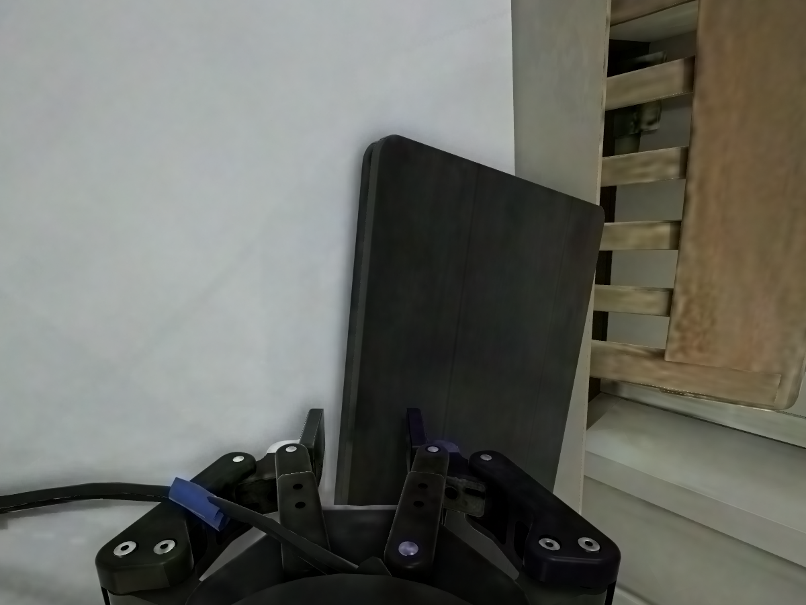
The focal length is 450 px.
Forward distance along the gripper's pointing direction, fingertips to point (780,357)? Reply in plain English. Measured along the approach axis, the fingertips are short of point (780,357) by 170 mm.
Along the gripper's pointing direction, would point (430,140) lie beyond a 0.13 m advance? No.
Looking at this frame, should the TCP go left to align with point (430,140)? No.
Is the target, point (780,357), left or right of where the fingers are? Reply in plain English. Point (780,357) is positioned to the gripper's right.
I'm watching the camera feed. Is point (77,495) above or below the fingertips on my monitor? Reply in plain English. In the frame, point (77,495) is below the fingertips.
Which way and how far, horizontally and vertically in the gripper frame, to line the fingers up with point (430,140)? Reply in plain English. Aligning the claw with point (430,140) in the tool frame takes 32 mm right and 132 mm up.
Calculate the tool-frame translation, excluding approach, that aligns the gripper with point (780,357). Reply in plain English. To center point (780,357) on the tool axis, the gripper moves 348 mm right and 19 mm down.
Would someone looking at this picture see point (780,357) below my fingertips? No.
